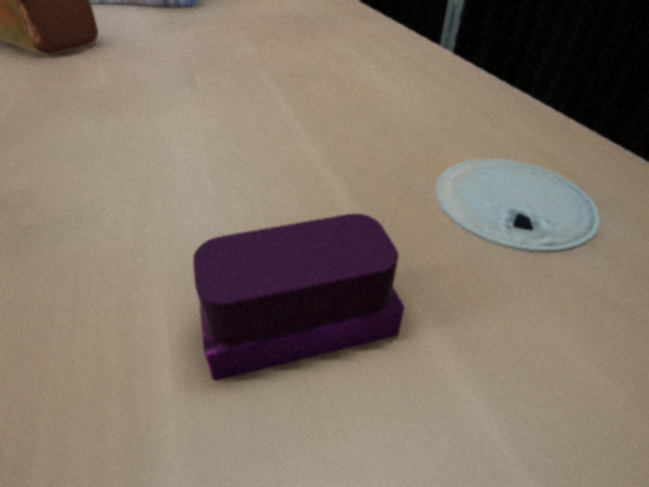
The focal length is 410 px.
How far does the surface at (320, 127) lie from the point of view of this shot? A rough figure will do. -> 26 centimeters
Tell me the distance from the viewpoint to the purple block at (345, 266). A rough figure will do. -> 12 centimeters
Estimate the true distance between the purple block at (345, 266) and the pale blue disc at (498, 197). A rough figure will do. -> 12 centimeters
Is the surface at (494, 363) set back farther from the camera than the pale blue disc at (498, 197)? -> no
